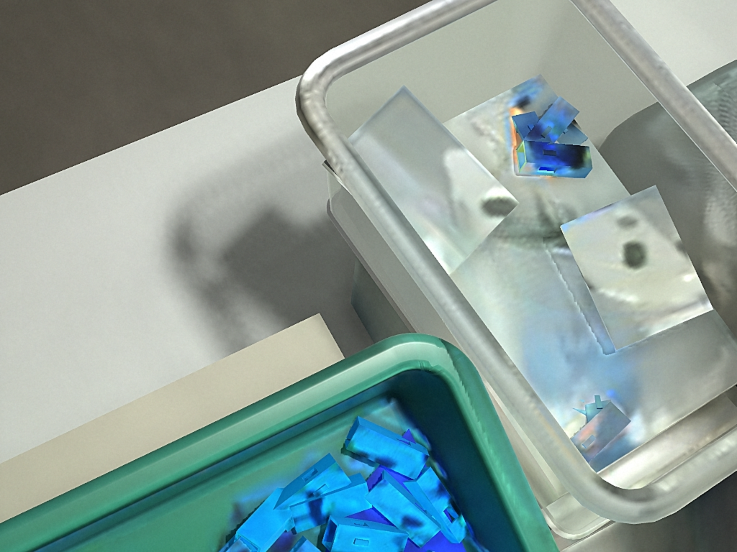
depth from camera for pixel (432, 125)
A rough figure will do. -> Close to 0.42 meters.
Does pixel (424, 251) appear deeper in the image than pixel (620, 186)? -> No
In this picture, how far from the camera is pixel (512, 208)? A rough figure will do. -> Estimated at 0.42 meters.
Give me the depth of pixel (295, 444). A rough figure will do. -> Around 0.40 meters.
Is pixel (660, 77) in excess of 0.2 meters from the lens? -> Yes
